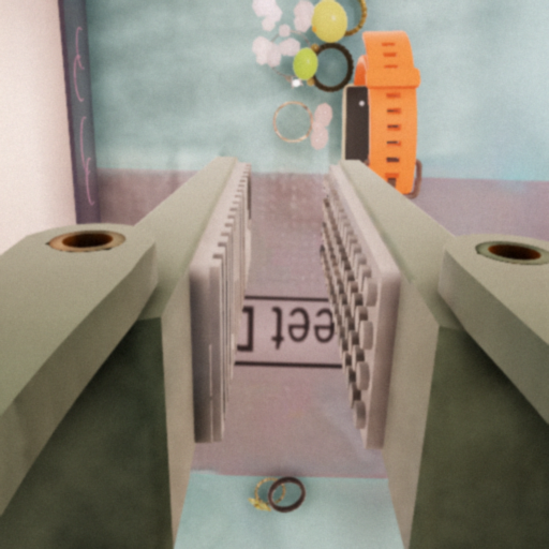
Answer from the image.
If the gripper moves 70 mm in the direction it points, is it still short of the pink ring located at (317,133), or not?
Yes.
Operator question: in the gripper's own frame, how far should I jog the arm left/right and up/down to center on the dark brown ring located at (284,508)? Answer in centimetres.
To line the gripper up with the dark brown ring located at (284,508) in its own frame, it should move 0.2 cm to the right and 21.3 cm down.
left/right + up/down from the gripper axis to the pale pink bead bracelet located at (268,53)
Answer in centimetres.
The sideways and vertical offset from the gripper's axis to the pale pink bead bracelet located at (268,53) is 0.7 cm to the left and 3.5 cm up.
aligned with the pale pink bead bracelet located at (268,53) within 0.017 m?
No.
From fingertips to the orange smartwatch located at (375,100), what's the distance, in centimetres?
Close to 9.9 cm.
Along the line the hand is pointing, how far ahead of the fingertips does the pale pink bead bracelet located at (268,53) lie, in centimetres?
Around 14.0 cm forward.
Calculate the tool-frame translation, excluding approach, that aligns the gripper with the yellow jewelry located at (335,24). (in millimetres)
The sideways and vertical offset from the gripper's axis to the yellow jewelry located at (335,24) is 21 mm to the right and 46 mm up.
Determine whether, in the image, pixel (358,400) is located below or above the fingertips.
Pixel (358,400) appears below the fingertips in the image.
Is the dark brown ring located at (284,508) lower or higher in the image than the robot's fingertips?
In the image, the dark brown ring located at (284,508) appears lower than the robot's fingertips.
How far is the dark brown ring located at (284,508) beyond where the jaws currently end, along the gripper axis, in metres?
0.144 m or so.
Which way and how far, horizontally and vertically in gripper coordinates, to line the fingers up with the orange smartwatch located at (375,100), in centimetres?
It's 3.2 cm to the right and 1.9 cm up in the gripper's frame.
